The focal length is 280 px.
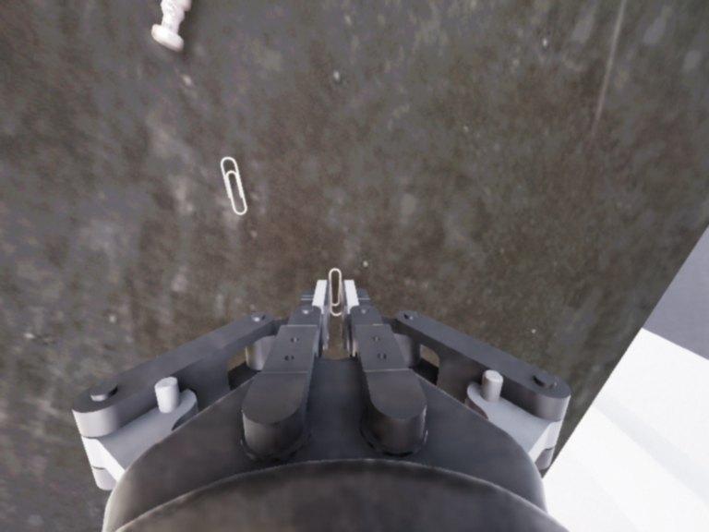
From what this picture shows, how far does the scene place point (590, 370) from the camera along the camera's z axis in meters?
0.196

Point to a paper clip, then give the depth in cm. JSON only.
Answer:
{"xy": [228, 182], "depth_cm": 14.4}

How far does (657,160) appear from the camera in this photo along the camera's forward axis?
0.157 m

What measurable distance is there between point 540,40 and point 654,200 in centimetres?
11.4

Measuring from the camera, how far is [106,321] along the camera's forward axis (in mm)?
166

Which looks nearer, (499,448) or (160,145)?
(499,448)

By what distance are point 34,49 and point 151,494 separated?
0.192 meters

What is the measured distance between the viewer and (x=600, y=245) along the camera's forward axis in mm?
169

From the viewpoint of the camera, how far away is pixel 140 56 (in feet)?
0.425

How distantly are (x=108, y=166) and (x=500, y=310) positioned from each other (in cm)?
23.4

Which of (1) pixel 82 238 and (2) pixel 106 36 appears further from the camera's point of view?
(1) pixel 82 238

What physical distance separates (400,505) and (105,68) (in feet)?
0.640

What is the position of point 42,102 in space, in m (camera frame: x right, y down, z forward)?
(-0.148, -0.077, 0.133)

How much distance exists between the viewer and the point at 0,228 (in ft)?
0.485

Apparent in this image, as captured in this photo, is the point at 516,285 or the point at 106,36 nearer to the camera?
the point at 106,36

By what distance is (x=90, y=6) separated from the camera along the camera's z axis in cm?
12.3

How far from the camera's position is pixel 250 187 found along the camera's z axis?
5.86 inches

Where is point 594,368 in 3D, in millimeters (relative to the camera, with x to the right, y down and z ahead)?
(168, 71, 196)
